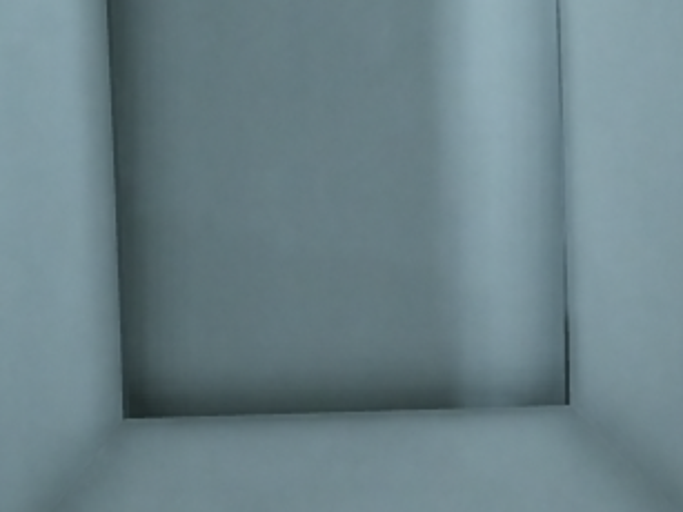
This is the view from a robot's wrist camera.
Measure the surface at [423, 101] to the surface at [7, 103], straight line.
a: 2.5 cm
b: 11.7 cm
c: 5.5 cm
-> c
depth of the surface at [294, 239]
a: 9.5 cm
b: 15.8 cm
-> b
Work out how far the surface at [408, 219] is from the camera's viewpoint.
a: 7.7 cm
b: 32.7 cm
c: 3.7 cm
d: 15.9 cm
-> d
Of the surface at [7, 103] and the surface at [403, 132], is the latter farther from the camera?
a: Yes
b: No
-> a
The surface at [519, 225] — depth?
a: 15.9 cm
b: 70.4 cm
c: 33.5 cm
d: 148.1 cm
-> a
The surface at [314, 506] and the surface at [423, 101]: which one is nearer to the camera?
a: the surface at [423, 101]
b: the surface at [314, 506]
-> b
